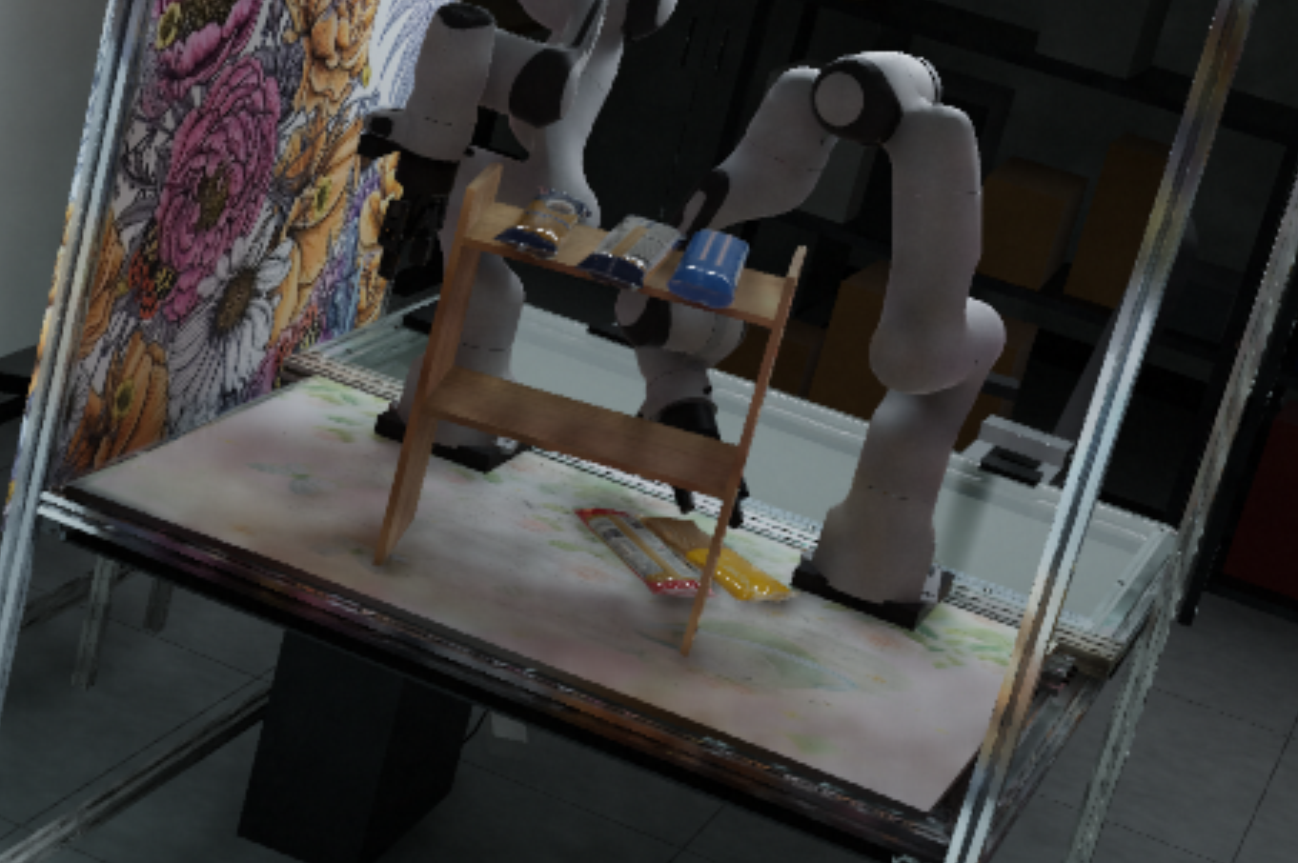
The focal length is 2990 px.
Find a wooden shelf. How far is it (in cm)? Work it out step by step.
Location: (538, 407)
Edges: (423, 360), (748, 452)
Size in the image = √((748 - 423)² + (452 - 360)²) = 338 px
Actual size ≈ 39.8 cm
Distance = focal length × actual size / size in the image = 2990 × 39.8 / 338 = 352.1 cm
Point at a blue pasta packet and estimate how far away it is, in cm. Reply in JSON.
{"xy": [716, 261], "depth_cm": 349.3}
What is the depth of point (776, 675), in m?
3.576
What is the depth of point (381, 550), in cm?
360.5
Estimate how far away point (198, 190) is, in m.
3.851
